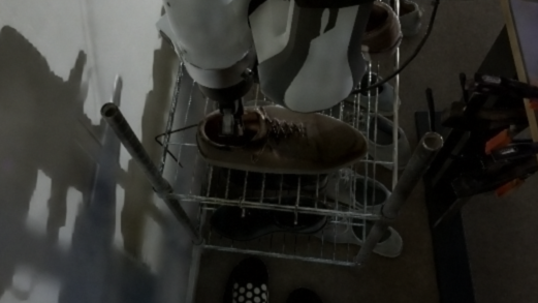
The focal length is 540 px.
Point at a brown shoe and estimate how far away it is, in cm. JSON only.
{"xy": [295, 141], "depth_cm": 85.0}
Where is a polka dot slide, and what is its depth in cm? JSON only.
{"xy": [251, 278], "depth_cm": 135.1}
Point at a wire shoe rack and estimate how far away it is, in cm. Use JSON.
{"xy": [429, 139], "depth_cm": 60.5}
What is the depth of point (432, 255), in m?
1.355
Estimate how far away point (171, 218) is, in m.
1.156
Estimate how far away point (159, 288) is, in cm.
108.1
